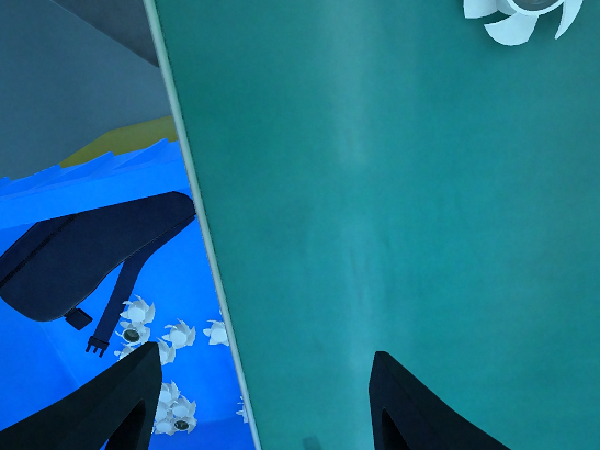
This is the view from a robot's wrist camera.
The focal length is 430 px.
From the end effector fingertips to point (x=67, y=194) it is 0.25 m.
To line up with point (x=144, y=231), the gripper must shift left.
In the pointing direction, the distance still to close between the jaws and point (x=144, y=231) is 0.34 m.
The TCP must translate sideways to align with point (x=195, y=222), by 0.10 m to the left.
To be level with point (x=195, y=222), the gripper must still advance 0.37 m.
